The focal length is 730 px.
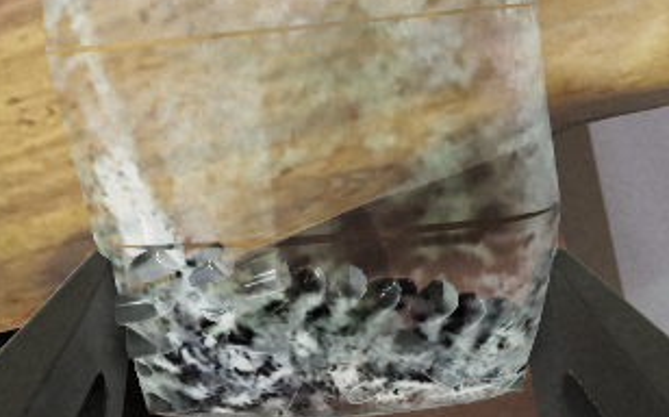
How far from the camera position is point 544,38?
0.142 m

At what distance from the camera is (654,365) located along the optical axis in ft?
0.236

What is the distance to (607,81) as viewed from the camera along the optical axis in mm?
149

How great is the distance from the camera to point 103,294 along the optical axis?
8.4 cm
